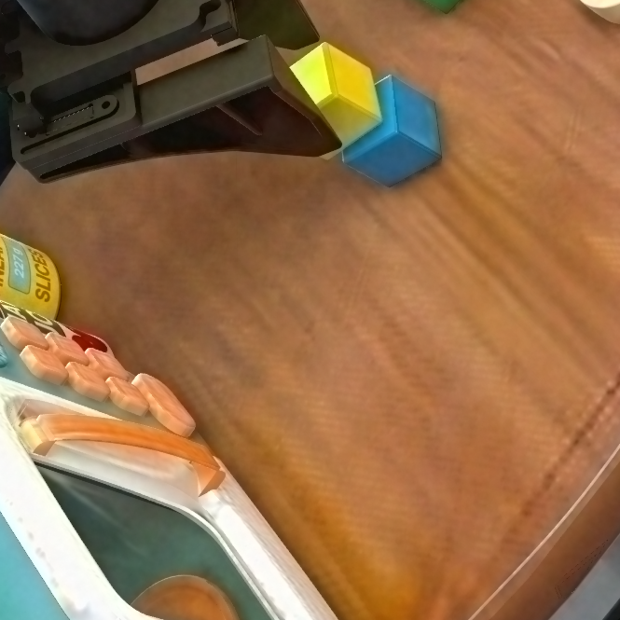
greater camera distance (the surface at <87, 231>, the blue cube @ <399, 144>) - the surface at <87, 231>
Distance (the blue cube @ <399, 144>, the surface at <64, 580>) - 243mm
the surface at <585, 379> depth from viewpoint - 725mm
